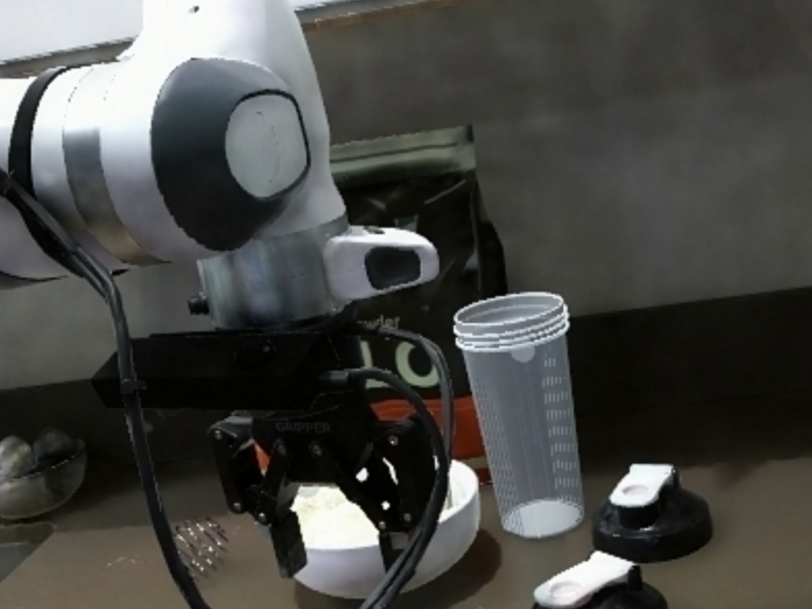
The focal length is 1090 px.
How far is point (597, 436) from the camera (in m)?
1.093
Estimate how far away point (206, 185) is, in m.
0.475
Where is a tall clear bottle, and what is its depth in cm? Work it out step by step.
Position in the image: (531, 384)
Endpoints: (507, 296), (537, 538)
Size in pixels = √((537 - 507)² + (538 - 296)²) = 244 px
Real size ≈ 20.2 cm
Distance = focal length · real size / size in pixels = 1090 · 20.2 / 244 = 90.2 cm
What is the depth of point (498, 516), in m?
0.952
